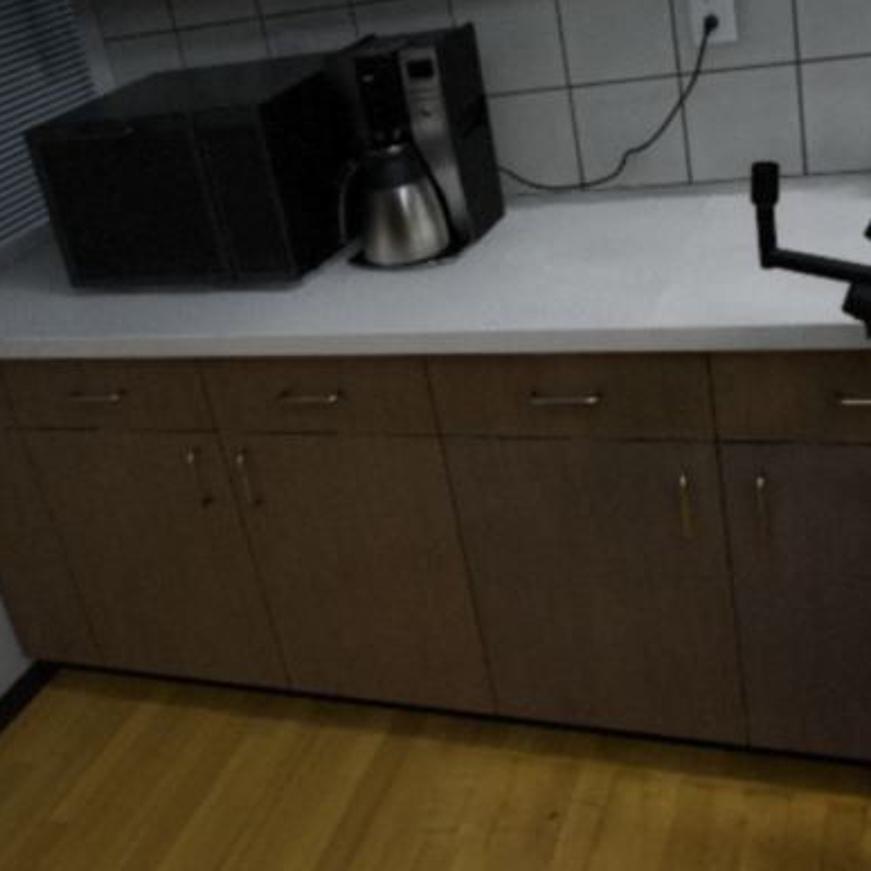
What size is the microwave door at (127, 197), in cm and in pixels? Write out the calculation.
True span ≈ 30.6 cm
Endpoints: (107, 121), (150, 285)
Span in pixels = √((150 − 107)² + (285 − 121)²) = 170 px
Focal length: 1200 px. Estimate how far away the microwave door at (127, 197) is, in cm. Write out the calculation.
Distance = focal length × true span / span in pixels = 1200 × 30.6 / 170 = 216.0 cm
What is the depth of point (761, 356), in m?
1.649
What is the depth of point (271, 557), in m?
2.168
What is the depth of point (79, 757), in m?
2.386
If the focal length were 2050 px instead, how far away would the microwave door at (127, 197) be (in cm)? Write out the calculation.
Distance = focal length × true span / span in pixels = 2050 × 30.6 / 170 = 369.0 cm
